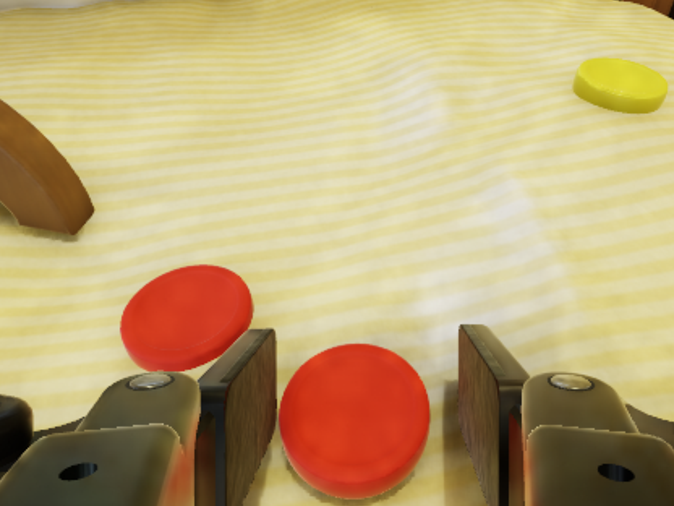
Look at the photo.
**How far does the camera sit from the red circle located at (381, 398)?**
That's 0.11 m.

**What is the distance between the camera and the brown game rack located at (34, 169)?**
0.15 m or so.

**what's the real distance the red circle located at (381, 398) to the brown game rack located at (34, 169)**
Roughly 0.12 m in a straight line.

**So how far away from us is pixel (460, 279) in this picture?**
Roughly 0.14 m.

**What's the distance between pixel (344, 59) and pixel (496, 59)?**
0.07 m

